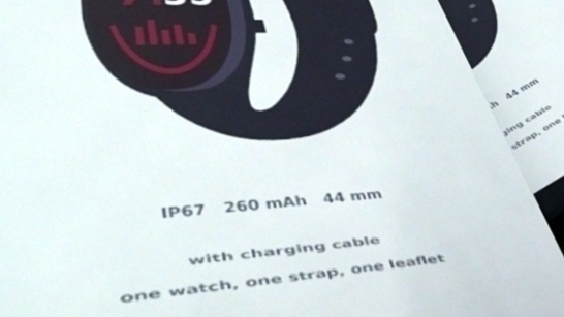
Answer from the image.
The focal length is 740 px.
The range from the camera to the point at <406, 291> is 4.7 in.
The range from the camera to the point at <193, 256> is 4.6 in.
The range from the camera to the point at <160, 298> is 4.4 in.
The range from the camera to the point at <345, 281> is 4.7 in.
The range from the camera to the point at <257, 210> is 4.9 in.
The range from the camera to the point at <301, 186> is 5.1 in.
